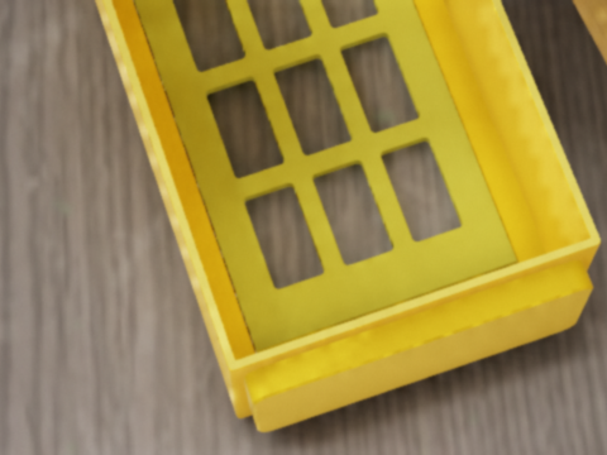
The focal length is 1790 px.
The depth of the yellow toy block at 521,194 is 32.4 cm.
Relative to the camera, the spot at pixel 197,301 sits at a depth of 31.9 cm.
In this image, the depth of the spot at pixel 559,354 is roughly 31.7 cm.
In camera coordinates, the spot at pixel 344,13 has a depth of 33.8 cm.
